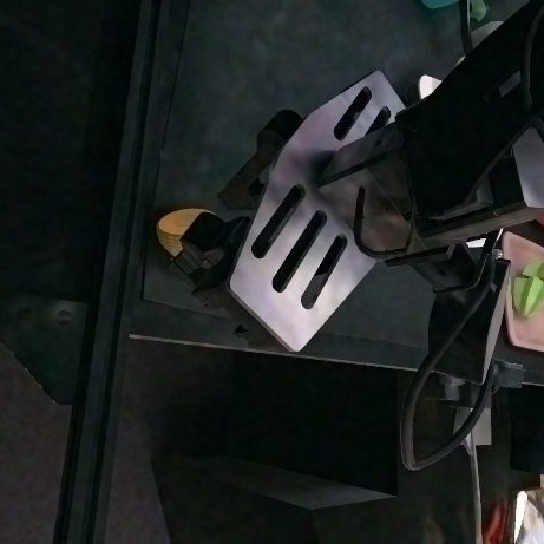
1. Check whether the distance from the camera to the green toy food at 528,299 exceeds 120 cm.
nope
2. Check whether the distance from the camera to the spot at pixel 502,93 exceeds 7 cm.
yep
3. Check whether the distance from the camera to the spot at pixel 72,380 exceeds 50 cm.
nope
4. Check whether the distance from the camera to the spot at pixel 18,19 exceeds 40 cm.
nope
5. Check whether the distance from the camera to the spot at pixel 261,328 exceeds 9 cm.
yep
